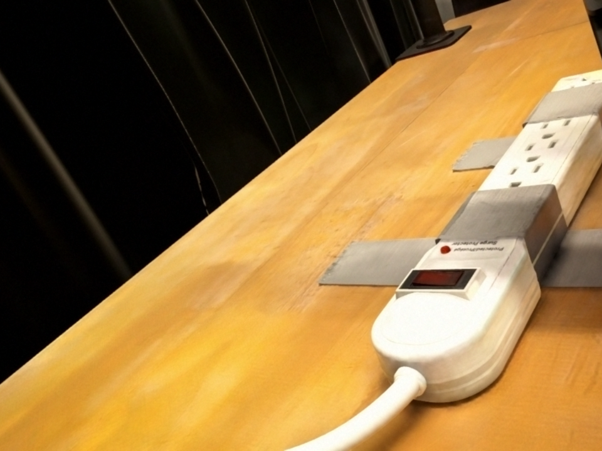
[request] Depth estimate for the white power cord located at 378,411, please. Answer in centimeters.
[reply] It's roughly 23.3 cm from the lens.
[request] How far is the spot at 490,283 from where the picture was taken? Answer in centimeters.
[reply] I'd estimate 26.1 cm.
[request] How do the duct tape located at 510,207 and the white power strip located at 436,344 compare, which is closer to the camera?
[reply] The nearer one is the white power strip.
